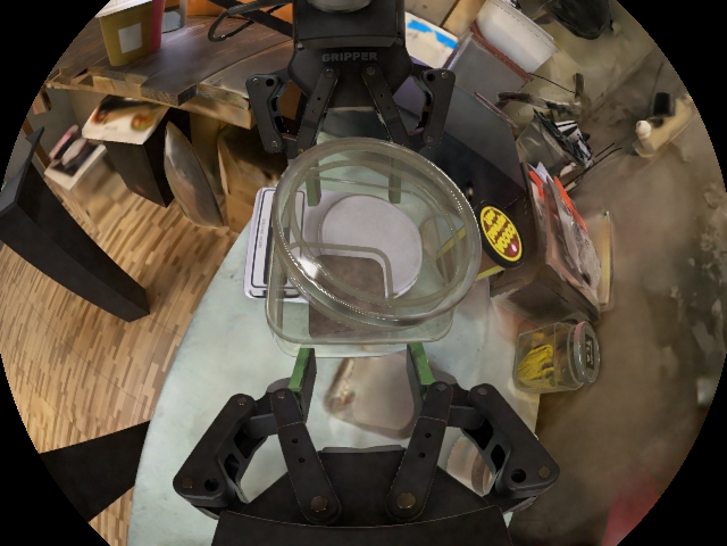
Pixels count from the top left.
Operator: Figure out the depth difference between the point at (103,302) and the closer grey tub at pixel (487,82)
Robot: roughly 172mm
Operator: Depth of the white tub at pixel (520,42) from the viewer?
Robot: roughly 325mm
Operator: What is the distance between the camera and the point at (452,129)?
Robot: roughly 350mm
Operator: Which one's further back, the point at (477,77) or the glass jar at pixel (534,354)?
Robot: the point at (477,77)
